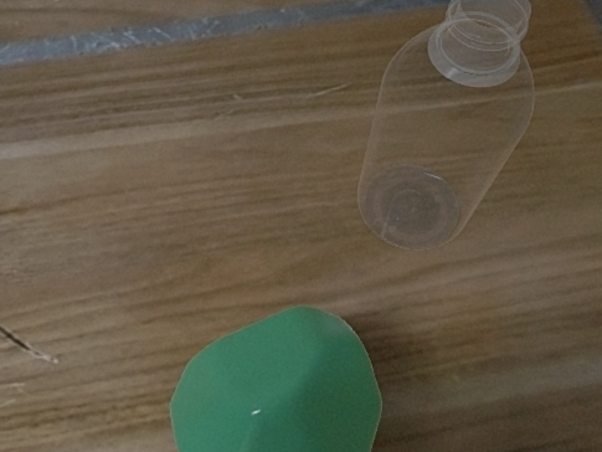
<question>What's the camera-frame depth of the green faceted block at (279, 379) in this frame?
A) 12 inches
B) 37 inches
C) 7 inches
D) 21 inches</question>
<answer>C)</answer>
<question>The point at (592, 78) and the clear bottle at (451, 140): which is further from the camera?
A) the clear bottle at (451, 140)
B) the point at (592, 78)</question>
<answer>B)</answer>
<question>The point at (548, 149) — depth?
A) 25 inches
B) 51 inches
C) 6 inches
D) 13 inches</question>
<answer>D)</answer>
